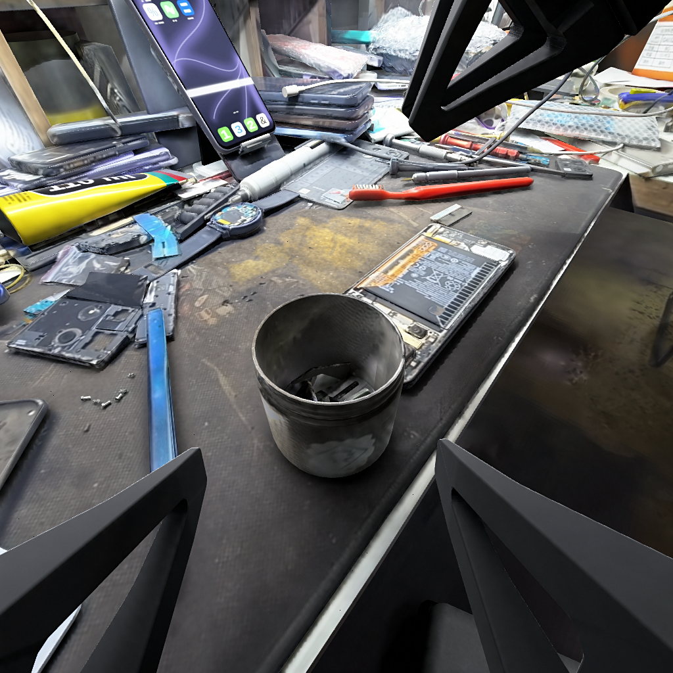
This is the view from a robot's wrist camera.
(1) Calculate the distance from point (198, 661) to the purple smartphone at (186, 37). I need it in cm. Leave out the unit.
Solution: 42.6
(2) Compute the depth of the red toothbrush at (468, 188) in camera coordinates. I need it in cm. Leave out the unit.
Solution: 33.4
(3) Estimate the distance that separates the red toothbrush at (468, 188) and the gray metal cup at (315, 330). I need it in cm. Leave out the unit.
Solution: 25.8
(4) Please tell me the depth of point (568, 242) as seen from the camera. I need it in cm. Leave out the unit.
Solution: 28.5
